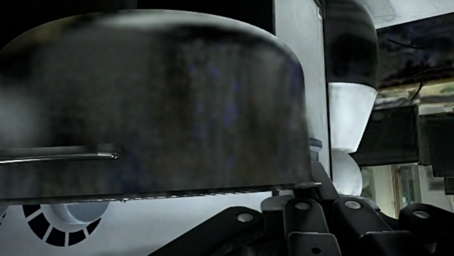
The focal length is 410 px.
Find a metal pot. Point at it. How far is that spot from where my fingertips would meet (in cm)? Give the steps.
Where the fingertips would meet: at (300, 183), depth ~ 17.1 cm
Metal pot: at (198, 94), depth ~ 10.8 cm
Forward = object depth - fingertip depth = 10.8 - 17.1 = -6.3 cm
Right of the fingertips ~ -3.8 cm
Down from the fingertips ~ -3.2 cm
Total distance = sqrt(forward**2 + right**2 + down**2) = sqrt((-6.3)**2 + (-3.8)**2 + (-3.2)**2) = 8.0 cm
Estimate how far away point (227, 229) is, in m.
0.113
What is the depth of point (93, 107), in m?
0.104
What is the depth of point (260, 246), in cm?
11.6
